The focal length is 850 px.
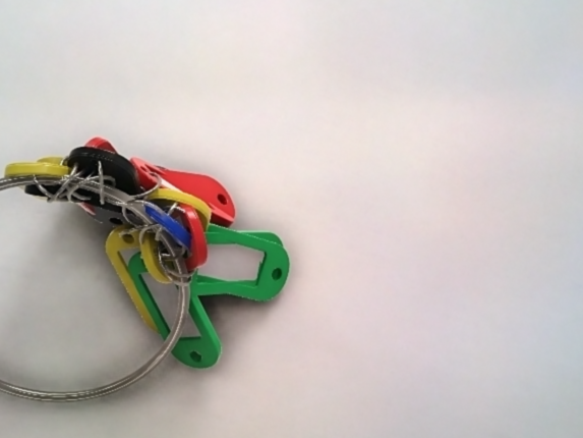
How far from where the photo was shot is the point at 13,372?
28.2 cm

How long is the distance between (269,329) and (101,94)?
0.103 meters

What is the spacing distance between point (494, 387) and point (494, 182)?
75mm

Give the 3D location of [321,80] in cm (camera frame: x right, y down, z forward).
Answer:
(1.1, -5.1, 31.5)

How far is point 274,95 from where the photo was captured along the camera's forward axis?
311 millimetres

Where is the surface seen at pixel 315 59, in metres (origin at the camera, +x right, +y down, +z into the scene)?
(0.009, -0.060, 0.316)

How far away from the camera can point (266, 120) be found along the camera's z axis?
12.17 inches

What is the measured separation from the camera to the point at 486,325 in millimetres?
306

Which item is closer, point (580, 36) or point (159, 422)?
point (159, 422)

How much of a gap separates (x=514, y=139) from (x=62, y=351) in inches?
7.14

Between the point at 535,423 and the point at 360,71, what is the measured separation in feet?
0.467

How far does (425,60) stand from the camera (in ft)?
1.055

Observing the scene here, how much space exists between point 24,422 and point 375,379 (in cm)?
11.9

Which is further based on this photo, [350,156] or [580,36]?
[580,36]

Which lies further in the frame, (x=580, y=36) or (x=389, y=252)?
(x=580, y=36)

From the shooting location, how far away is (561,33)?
33.1cm

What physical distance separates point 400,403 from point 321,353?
33mm

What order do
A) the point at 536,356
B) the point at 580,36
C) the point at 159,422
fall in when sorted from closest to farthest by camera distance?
the point at 159,422, the point at 536,356, the point at 580,36

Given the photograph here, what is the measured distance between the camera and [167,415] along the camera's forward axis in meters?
0.286

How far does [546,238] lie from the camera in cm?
31.5

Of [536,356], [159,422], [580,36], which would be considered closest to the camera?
[159,422]

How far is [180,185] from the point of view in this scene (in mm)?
281

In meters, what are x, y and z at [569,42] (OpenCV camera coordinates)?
(0.109, -0.069, 0.331)
